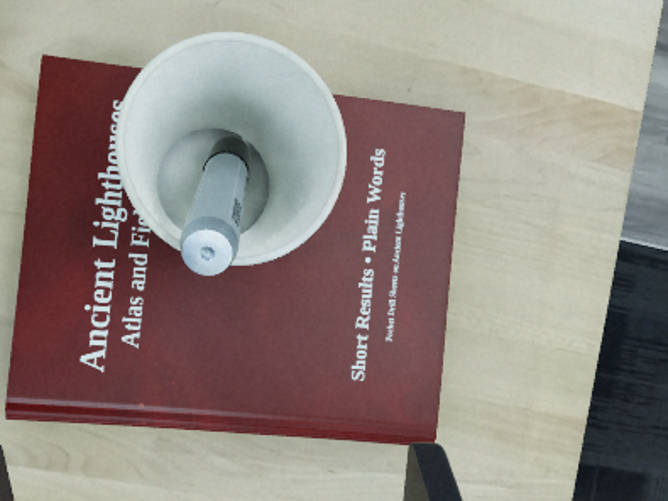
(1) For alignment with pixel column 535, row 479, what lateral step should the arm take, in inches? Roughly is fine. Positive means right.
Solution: +8
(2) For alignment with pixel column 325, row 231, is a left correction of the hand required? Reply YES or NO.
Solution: NO
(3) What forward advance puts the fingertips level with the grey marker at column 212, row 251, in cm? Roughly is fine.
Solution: 7
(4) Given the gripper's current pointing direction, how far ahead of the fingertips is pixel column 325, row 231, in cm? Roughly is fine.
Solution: 21
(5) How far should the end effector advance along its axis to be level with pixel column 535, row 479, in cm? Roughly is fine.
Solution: 19
